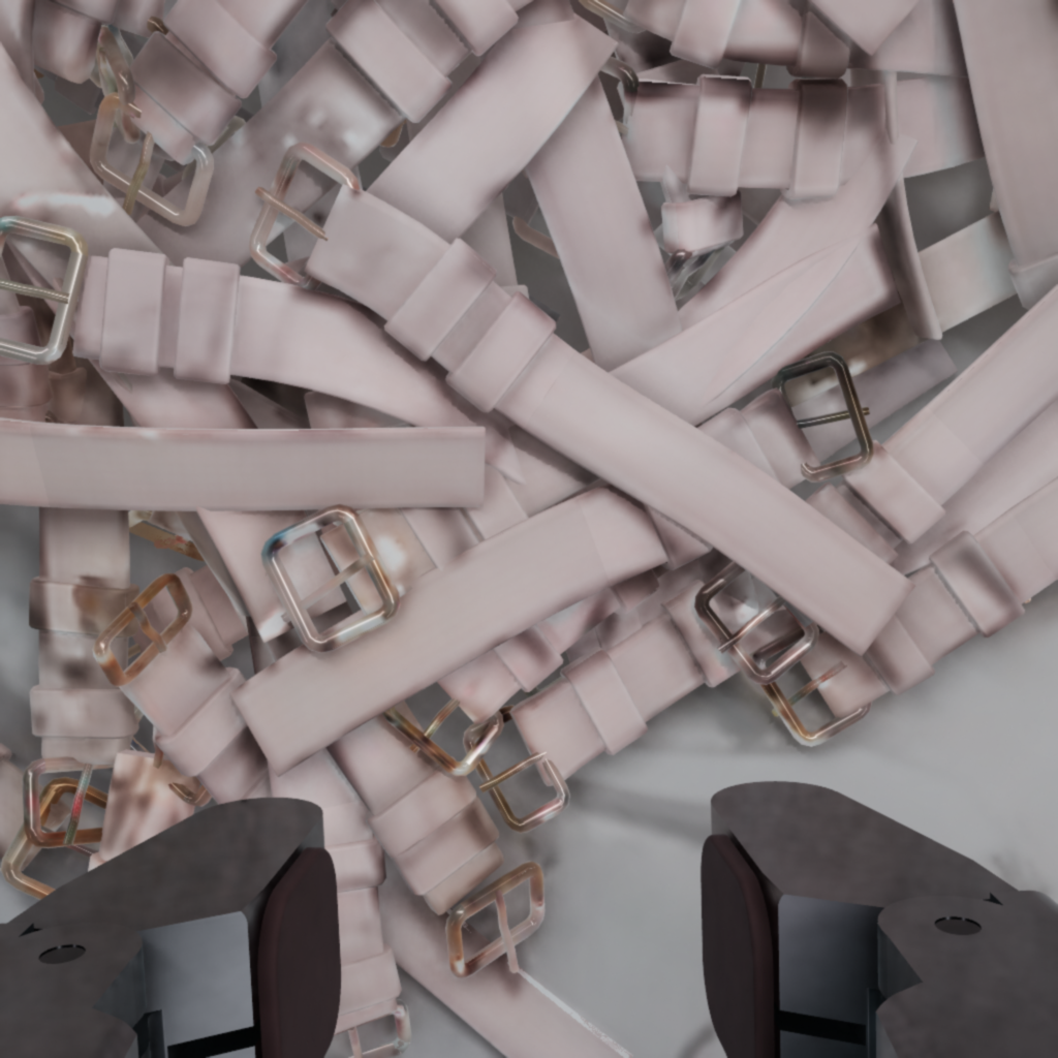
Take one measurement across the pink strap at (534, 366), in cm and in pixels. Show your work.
True size: about 16.3 cm
Endpoints: (258, 187), (901, 604)
Size in the image = sqrt((901 - 258)^2 + (604 - 187)^2) = 766 px
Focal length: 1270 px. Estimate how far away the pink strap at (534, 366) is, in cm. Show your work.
Distance from the camera = focal length * true size / size in the image = 1270 * 16.3 / 766 = 27.0 cm
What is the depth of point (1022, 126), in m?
0.271
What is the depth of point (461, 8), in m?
0.248
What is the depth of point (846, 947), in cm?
15.4
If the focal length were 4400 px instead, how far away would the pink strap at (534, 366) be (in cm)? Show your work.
Distance from the camera = focal length * true size / size in the image = 4400 * 16.3 / 766 = 93.6 cm
